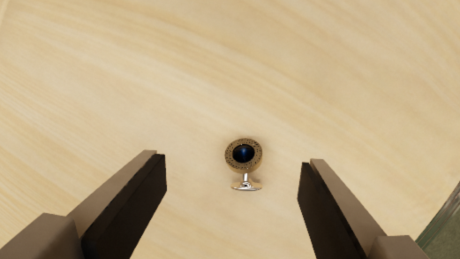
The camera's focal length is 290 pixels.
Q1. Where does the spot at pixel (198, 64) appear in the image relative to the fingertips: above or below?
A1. Above.

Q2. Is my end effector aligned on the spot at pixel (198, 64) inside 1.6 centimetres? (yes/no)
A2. No.

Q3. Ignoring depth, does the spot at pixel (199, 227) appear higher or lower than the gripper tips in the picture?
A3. Lower.

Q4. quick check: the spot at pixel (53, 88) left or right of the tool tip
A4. Left.

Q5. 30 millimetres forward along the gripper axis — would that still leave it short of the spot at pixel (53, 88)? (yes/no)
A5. Yes.

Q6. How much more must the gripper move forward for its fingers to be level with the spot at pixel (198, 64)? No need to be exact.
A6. Roughly 6 centimetres.

